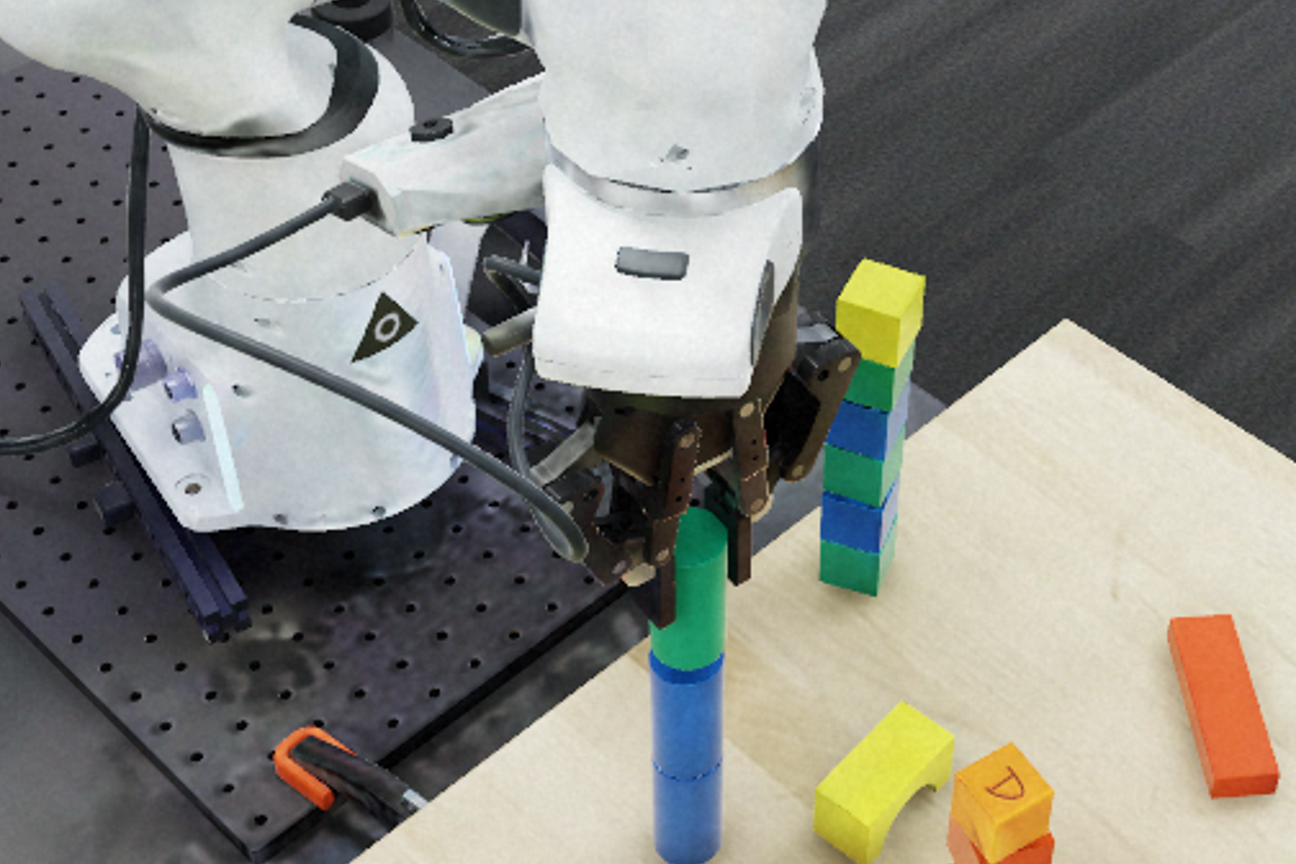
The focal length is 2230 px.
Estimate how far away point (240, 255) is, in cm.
71.6
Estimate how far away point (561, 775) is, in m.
0.963
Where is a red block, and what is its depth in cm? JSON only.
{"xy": [1230, 718], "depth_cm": 99.2}
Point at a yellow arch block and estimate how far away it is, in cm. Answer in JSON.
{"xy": [842, 816], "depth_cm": 92.7}
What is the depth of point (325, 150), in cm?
100.2
